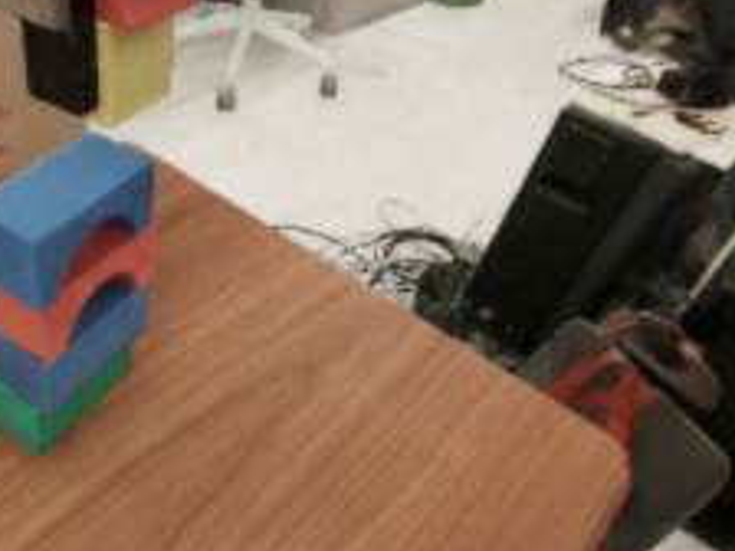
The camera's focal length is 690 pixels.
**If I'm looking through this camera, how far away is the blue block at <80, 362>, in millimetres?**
About 238 millimeters.

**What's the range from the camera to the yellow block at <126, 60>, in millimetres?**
About 170 millimeters.

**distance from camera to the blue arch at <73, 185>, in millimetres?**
About 202 millimeters.

